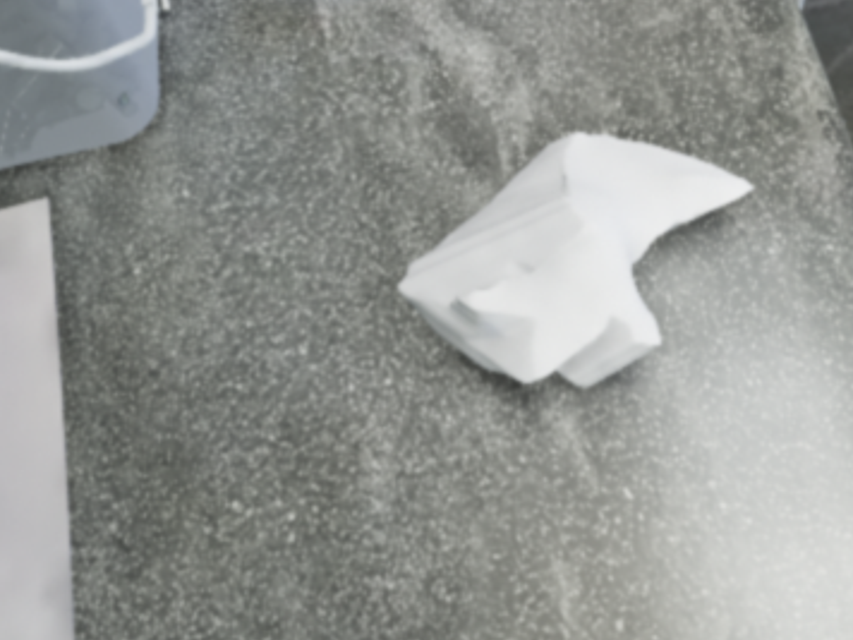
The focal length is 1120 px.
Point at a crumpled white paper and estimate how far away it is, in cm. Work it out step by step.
Location: (564, 233)
Edges: (472, 359), (700, 160)
Size in the image = sqrt((700 - 472)**2 + (359 - 160)**2) = 303 px
Real size ~ 16.6 cm
Distance = focal length * real size / size in the image = 1120 * 16.6 / 303 = 61.4 cm
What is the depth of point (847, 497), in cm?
56.5
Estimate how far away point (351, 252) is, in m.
0.65
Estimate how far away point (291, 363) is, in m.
0.62
